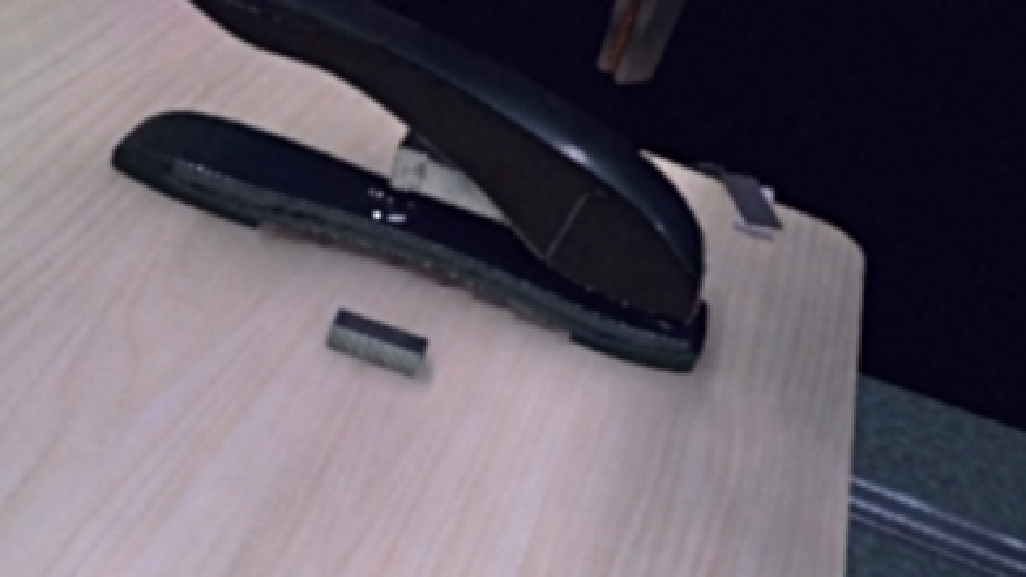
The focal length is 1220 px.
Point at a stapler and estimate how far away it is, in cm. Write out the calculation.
Location: (554, 220)
Endpoints: (400, 255), (473, 52)
Apparent size = √((473 - 400)² + (255 - 52)²) = 216 px
True size ≈ 8.2 cm
Depth = focal length · true size / apparent size = 1220 · 8.2 / 216 = 46.3 cm
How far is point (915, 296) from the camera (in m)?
1.65
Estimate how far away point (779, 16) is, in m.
1.46
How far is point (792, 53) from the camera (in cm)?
148.9
